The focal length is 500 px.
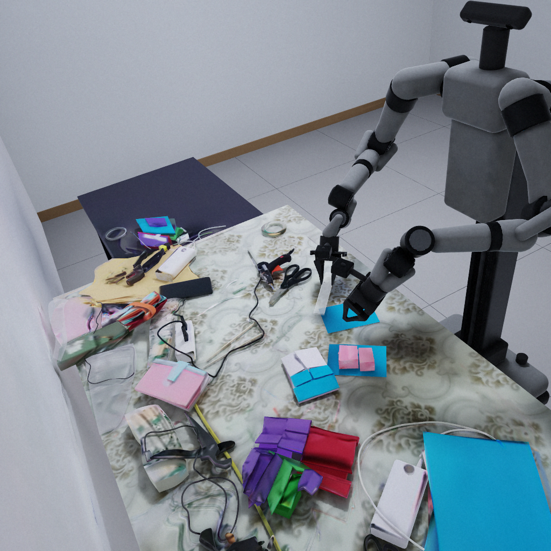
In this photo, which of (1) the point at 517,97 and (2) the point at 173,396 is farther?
(2) the point at 173,396

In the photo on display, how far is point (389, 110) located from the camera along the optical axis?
4.767 ft

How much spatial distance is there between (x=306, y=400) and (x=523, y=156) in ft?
2.398

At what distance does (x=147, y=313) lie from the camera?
4.743 ft

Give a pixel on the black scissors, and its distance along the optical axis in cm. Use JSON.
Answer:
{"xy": [290, 282], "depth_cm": 156.1}

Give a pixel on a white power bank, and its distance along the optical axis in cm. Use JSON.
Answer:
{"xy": [398, 497], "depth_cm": 96.4}

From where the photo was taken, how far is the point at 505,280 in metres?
1.693

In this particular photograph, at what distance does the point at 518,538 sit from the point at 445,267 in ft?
6.459

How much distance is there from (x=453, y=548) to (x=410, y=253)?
565 millimetres

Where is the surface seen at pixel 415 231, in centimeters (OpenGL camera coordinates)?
(29.7, 9.4, -107.2)

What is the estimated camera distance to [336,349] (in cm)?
133.1

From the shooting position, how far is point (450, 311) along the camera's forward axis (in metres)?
2.460

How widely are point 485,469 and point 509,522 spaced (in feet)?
0.348

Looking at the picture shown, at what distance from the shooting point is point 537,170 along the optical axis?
1.069 metres

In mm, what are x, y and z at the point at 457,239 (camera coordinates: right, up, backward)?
(387, 76, -1071)

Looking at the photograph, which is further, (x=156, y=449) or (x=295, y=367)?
(x=295, y=367)

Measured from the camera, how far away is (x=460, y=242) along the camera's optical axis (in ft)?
3.517

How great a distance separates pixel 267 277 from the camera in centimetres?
156.9

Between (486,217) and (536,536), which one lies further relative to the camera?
(486,217)
